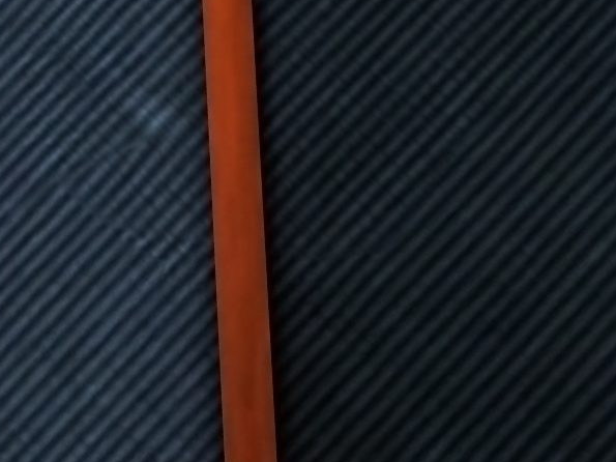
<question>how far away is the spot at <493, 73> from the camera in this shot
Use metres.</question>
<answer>0.183 m</answer>
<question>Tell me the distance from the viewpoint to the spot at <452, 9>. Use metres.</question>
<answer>0.185 m</answer>
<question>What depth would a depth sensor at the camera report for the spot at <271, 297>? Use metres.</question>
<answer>0.177 m</answer>
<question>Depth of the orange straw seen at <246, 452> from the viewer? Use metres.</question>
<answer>0.165 m</answer>
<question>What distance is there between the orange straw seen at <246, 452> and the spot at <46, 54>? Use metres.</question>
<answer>0.077 m</answer>
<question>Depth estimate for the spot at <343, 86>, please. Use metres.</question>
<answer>0.182 m</answer>
